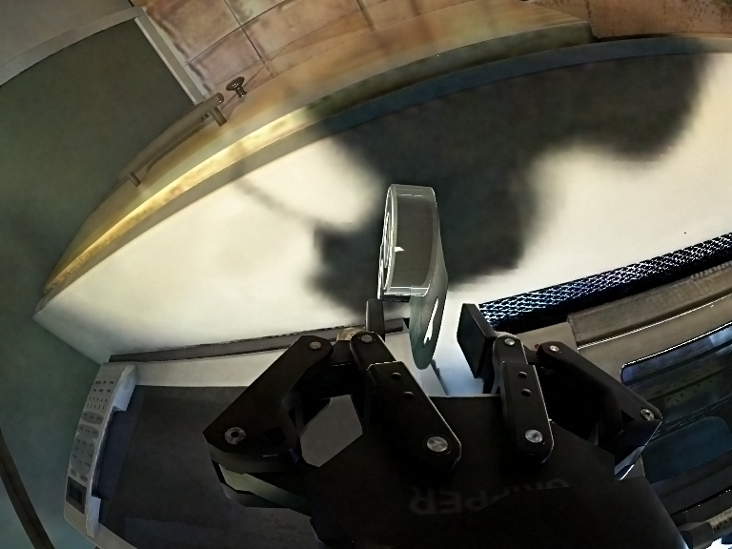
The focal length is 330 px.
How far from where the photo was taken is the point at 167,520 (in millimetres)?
223

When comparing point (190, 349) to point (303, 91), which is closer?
point (303, 91)

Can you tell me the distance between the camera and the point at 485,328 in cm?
13.6

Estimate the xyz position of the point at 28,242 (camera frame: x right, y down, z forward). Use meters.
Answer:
(-0.646, -0.061, 0.398)

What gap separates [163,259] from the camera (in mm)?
253

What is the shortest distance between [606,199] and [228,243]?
0.281 meters

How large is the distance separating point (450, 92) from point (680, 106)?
158mm

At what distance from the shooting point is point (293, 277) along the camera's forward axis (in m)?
0.267

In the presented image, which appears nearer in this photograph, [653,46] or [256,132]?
[653,46]

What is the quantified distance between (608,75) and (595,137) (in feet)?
0.135

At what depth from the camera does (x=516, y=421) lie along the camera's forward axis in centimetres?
7.3

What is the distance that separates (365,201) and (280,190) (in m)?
0.054

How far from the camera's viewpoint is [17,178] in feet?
1.231

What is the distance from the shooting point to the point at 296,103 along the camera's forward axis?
21.4cm

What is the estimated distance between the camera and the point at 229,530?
0.204 metres

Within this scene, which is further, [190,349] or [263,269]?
[190,349]

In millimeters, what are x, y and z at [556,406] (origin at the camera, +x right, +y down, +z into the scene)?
(77, 54, 113)

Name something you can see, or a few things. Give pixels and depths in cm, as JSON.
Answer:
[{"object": "clear tape pack", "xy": [413, 267], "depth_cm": 16.4}]
